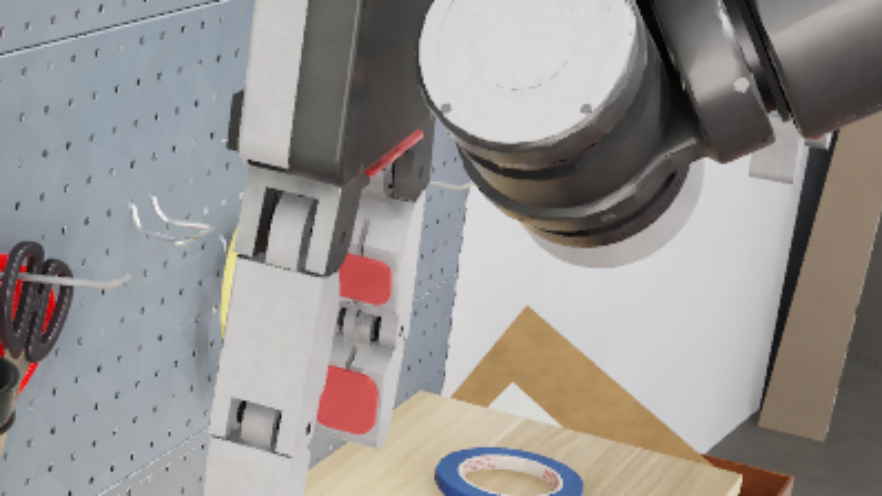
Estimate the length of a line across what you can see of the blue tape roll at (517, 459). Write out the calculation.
Physical span ≈ 11.6 cm
Edges: (434, 477), (582, 488)
Apparent span = √((582 - 434)² + (488 - 477)²) = 148 px
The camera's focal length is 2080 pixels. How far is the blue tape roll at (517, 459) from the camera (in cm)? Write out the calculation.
Depth = focal length · physical span / apparent span = 2080 · 11.6 / 148 = 163.0 cm
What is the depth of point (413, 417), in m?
1.765
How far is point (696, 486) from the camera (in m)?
1.689
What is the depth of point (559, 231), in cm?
75.1
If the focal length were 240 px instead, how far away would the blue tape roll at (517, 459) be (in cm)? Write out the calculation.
Depth = focal length · physical span / apparent span = 240 · 11.6 / 148 = 18.8 cm
